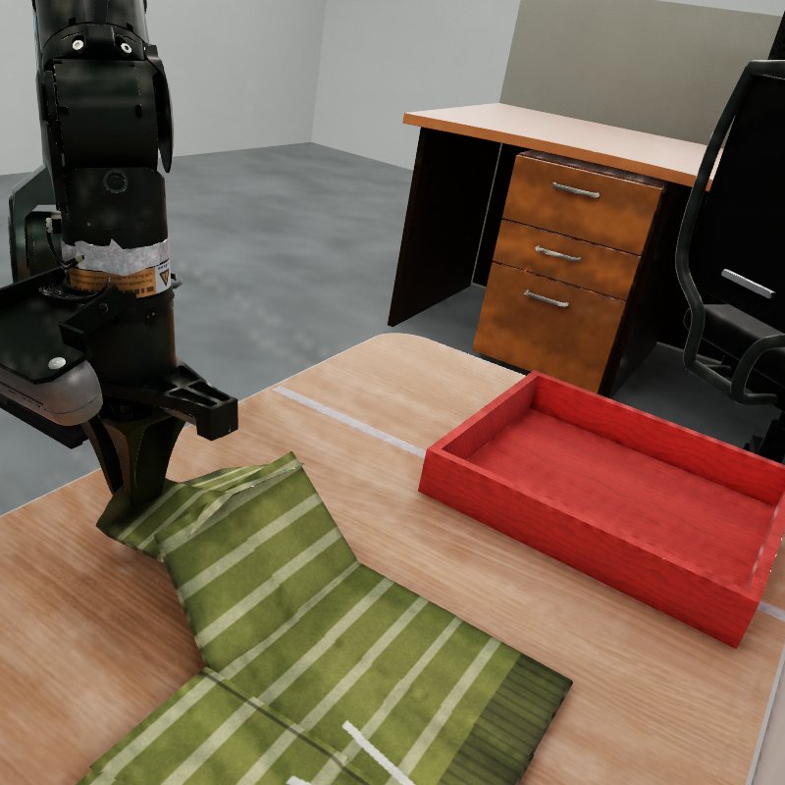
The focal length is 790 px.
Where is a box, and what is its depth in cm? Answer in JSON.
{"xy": [611, 486], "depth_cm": 64.4}
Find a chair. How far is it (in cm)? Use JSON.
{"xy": [769, 198], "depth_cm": 161.9}
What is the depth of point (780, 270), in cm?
160.2
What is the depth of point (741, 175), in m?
1.683
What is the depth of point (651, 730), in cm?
43.2
